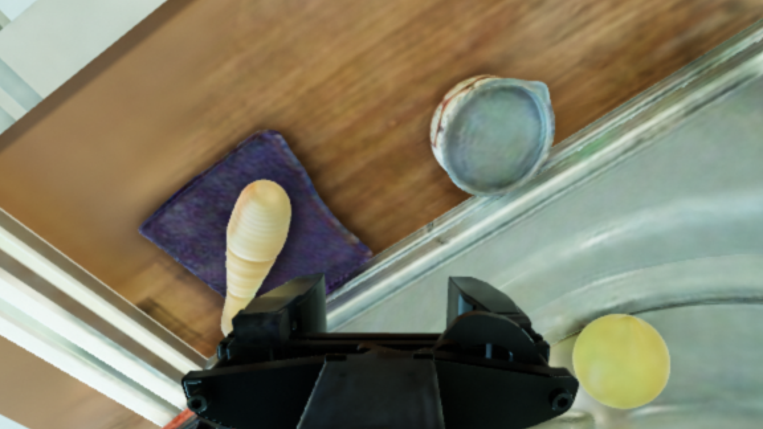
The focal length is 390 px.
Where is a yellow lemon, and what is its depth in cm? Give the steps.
Pixel: (631, 347)
Edge pixels: (588, 394), (654, 329)
Size in pixels = √((654 − 588)² + (394 − 329)²) = 93 px
Real size ≈ 4.3 cm
Distance = focal length × real size ÷ size in pixels = 390 × 4.3 ÷ 93 = 18.0 cm
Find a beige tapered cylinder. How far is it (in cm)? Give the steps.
Pixel: (252, 229)
Edge pixels: (226, 251), (271, 266)
Size in pixels = √((271 − 226)² + (266 − 251)²) = 47 px
Real size ≈ 2.6 cm
Distance = focal length × real size ÷ size in pixels = 390 × 2.6 ÷ 47 = 21.6 cm
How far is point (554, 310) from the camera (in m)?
0.209
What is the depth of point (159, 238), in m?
0.239
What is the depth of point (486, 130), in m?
0.224
